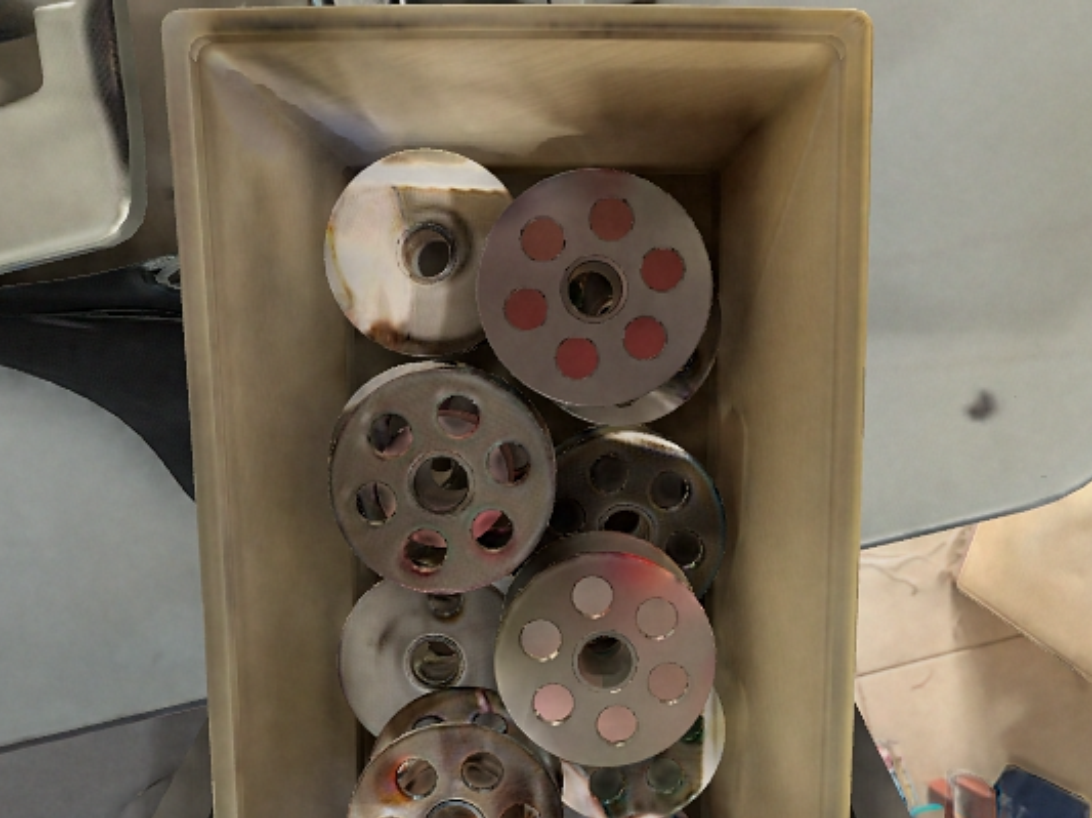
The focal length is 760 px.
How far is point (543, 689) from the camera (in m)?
0.09
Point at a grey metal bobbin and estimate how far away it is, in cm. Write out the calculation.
Location: (396, 464)
Edge pixels: (441, 367), (441, 594)
Apparent span = 594 - 367 = 227 px
True span ≈ 2.6 cm
Distance = focal length * true span / apparent span = 760 * 2.6 / 227 = 8.7 cm
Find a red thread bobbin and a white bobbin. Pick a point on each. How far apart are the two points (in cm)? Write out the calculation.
Red thread bobbin: pixel (593, 372), depth ≈ 8.6 cm
White bobbin: pixel (388, 308), depth ≈ 9.6 cm
Gap across the image ≈ 2.7 cm
Depth gap = 9.6 - 8.6 = 1.0 cm
Distance = sqrt(gap across the image^2 + depth gap^2) = sqrt(2.7^2 + 1.0^2) = 2.9 cm
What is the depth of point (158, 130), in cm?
17.2
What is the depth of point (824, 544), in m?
0.07
